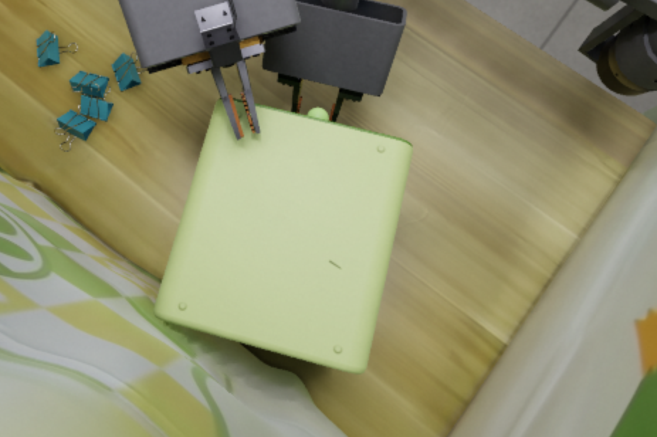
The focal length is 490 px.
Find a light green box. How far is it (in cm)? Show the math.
Position in the image: (277, 207)
Endpoints: (257, 347), (324, 109)
Span in pixels = sqrt((324 - 257)^2 + (347 - 109)^2) = 247 px
Real span: about 22.9 cm
Depth = focal length * real span / span in pixels = 490 * 22.9 / 247 = 45.4 cm
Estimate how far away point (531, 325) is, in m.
0.60
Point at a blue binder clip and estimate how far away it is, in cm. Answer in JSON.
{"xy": [73, 118], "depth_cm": 68.6}
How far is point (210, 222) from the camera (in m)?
0.44
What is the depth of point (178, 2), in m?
0.39
